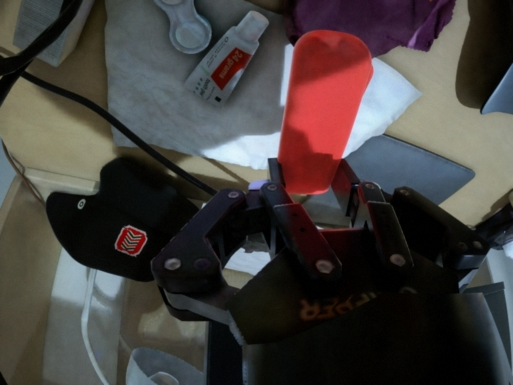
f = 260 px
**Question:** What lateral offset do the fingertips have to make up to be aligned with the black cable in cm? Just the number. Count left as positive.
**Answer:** 8.9

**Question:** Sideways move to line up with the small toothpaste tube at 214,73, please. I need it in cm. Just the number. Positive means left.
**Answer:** 6.4

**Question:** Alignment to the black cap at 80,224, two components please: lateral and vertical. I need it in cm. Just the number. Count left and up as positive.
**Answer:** 27.3, -11.5

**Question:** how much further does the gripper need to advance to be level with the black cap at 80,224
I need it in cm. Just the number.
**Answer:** 8.6

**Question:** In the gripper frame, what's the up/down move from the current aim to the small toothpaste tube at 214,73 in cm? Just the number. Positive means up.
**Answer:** 6.0

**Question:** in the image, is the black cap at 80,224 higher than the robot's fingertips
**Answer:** no

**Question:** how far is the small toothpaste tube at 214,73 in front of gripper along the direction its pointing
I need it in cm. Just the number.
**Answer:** 5.2

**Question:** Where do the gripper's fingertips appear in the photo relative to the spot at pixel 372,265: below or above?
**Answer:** above

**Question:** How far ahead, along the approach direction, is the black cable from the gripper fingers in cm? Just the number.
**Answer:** 2.8

